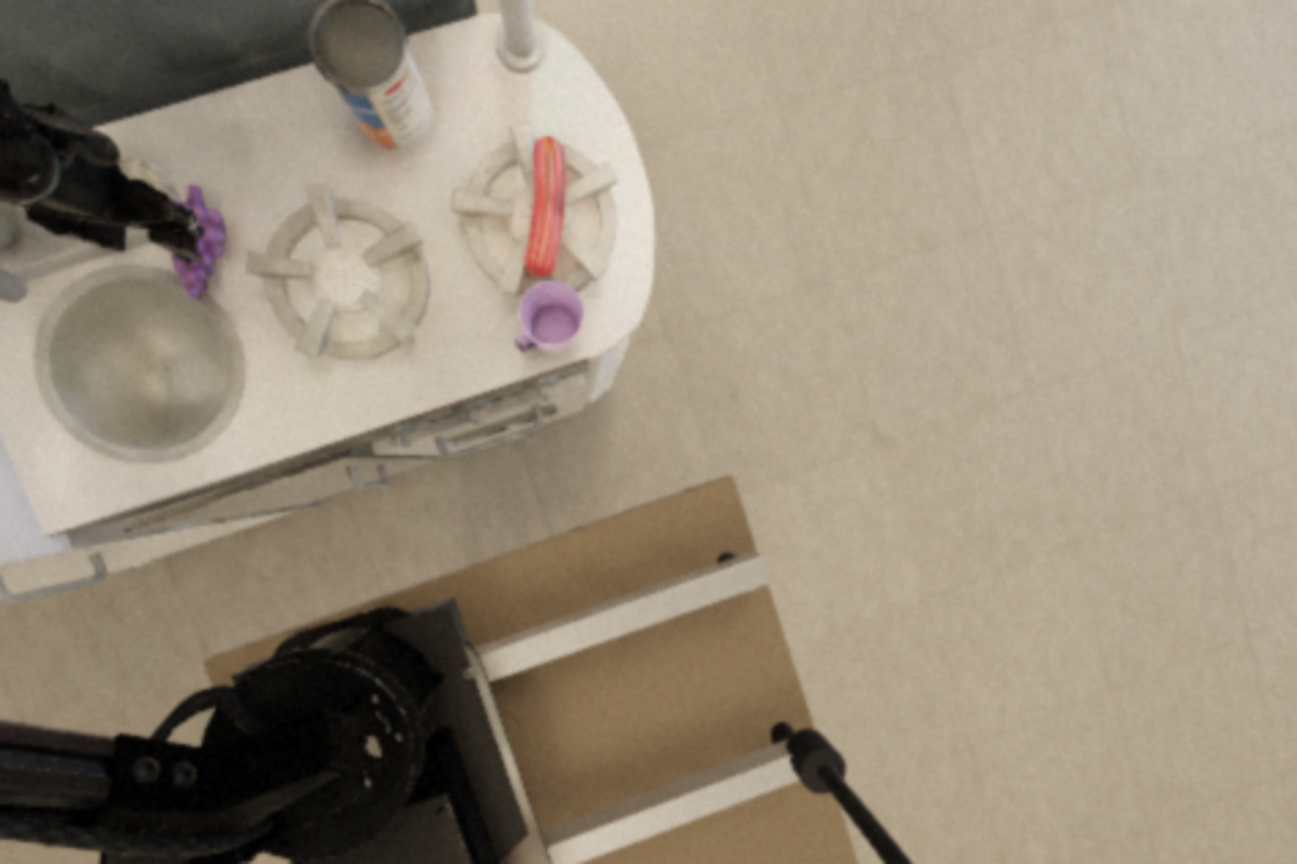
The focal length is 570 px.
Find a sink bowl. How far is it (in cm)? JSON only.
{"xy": [113, 399], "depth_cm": 50.5}
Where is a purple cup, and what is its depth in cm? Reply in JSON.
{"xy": [551, 317], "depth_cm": 49.9}
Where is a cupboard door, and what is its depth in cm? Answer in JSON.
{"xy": [352, 470], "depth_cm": 61.8}
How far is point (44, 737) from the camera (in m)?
0.168
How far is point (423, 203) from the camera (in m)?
0.484
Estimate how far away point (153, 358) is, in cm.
52.3
